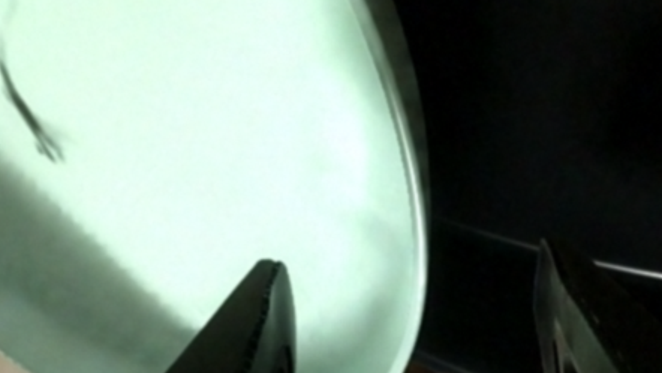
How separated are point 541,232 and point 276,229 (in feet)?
0.169

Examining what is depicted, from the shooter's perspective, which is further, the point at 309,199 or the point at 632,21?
the point at 309,199

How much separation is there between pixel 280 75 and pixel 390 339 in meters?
0.050

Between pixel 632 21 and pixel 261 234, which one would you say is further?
pixel 261 234

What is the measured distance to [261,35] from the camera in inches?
4.46

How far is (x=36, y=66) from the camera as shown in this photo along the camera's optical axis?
0.149m

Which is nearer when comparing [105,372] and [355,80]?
[355,80]

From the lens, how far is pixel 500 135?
0.113m

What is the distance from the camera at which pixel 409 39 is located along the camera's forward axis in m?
0.109

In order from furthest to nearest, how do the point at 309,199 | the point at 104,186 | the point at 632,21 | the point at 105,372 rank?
the point at 105,372, the point at 104,186, the point at 309,199, the point at 632,21

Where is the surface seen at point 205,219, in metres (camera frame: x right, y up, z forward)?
(-0.027, -0.007, 0.151)

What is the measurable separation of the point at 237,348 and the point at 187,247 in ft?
0.294

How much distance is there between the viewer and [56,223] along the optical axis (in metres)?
0.185

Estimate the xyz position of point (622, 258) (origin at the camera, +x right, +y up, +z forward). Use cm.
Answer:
(5.0, -1.2, 11.8)

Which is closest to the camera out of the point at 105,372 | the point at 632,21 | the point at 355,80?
the point at 632,21

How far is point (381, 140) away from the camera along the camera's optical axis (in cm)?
11.3

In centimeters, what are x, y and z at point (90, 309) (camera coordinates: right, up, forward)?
(-6.7, -3.4, 20.2)

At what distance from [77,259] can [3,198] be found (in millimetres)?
26

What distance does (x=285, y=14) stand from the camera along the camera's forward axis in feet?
0.356

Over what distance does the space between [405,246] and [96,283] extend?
4.18 inches

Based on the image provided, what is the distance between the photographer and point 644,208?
10.6 cm

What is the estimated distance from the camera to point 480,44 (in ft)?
0.333
